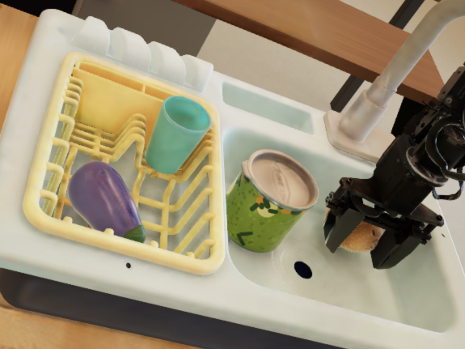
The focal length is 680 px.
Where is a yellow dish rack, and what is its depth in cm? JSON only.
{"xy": [114, 85], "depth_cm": 52.8}
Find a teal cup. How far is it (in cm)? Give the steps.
Location: (175, 126)
Edges: (158, 171), (194, 100)
Span in the image = √((194 − 158)² + (171 − 100)²) = 80 px
Actual span ≈ 6.2 cm
Distance from the camera = focal length × actual span ÷ span in the image = 680 × 6.2 ÷ 80 = 52.7 cm
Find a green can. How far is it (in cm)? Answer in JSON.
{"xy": [251, 207], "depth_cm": 53.9}
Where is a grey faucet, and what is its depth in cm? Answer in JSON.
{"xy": [375, 104], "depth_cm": 62.0}
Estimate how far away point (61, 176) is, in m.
0.44
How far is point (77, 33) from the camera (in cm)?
54.2
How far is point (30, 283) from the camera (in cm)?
42.8
